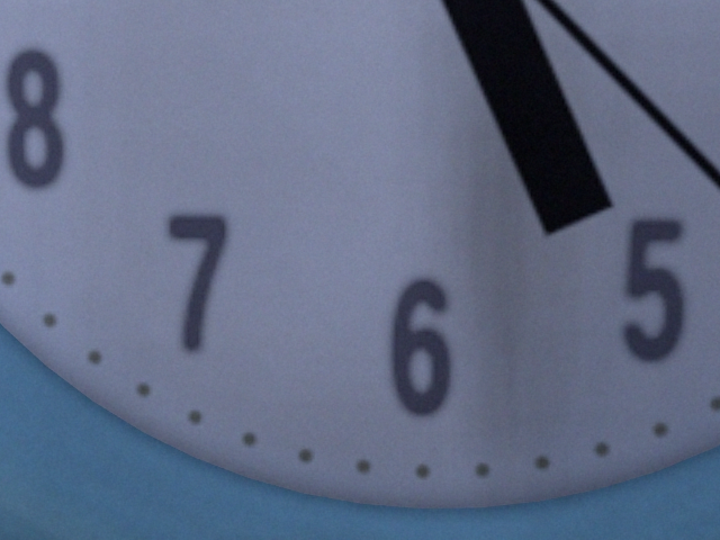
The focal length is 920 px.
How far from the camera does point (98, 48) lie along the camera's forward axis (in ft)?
0.170

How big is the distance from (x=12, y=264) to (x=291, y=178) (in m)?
0.017

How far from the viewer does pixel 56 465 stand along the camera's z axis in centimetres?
4.9

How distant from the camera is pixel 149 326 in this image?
53 mm

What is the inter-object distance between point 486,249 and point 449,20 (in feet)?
0.041

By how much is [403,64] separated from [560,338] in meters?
0.017

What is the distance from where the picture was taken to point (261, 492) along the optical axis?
0.053m

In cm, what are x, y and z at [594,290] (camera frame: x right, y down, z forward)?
(1.3, 0.1, 5.1)

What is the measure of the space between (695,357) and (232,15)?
0.032m

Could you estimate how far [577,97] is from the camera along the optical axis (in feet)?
0.163

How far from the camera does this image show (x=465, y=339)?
5.2 centimetres

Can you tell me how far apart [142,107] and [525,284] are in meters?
0.024

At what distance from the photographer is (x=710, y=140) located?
0.049 metres

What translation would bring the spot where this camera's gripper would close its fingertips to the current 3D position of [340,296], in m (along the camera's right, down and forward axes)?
(-0.006, -0.010, -0.021)

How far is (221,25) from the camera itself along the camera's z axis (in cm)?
5.1

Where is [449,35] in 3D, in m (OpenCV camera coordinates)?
(0.005, -0.013, 0.050)

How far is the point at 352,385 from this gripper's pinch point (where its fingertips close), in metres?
0.022

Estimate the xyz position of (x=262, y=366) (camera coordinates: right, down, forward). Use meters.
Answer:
(-0.006, 0.006, 0.053)

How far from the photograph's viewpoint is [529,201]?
0.051m
